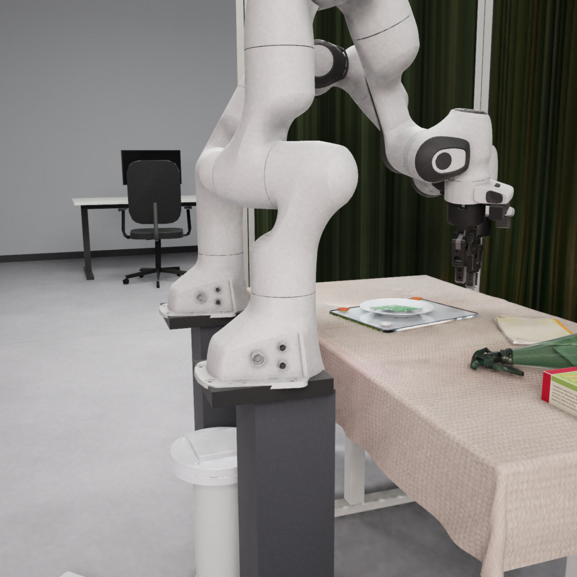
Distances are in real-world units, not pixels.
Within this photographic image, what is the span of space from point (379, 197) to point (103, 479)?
139.1 cm

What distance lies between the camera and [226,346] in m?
1.02

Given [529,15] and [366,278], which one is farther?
[366,278]

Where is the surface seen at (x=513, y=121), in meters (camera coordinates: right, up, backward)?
(0.679, 0.504, -1.915)

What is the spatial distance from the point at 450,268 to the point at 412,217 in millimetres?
220

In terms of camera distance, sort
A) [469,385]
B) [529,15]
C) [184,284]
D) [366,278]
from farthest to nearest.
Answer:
[366,278], [529,15], [184,284], [469,385]

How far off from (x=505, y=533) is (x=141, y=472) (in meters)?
1.73

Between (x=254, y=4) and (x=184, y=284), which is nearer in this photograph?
(x=254, y=4)

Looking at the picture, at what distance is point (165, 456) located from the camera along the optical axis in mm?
2407

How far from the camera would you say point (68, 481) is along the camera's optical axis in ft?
7.29

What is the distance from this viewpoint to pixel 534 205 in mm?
1869

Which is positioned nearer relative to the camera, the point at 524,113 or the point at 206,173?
the point at 206,173

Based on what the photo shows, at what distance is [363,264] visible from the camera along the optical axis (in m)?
2.31

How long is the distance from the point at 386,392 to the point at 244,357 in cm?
25.1

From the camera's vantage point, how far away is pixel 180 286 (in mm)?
1490

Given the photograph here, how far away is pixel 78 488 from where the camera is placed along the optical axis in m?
2.17

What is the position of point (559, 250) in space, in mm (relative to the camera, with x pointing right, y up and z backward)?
(766, 108, -1791)

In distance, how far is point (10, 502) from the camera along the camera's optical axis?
208.4cm

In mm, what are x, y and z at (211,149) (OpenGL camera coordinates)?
(-172, 312, -1422)

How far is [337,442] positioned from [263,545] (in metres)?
1.47

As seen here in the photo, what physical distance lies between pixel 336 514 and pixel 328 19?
165.2 centimetres

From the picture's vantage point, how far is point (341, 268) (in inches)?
92.48

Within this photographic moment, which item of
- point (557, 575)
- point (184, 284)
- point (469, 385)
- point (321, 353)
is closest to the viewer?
point (469, 385)
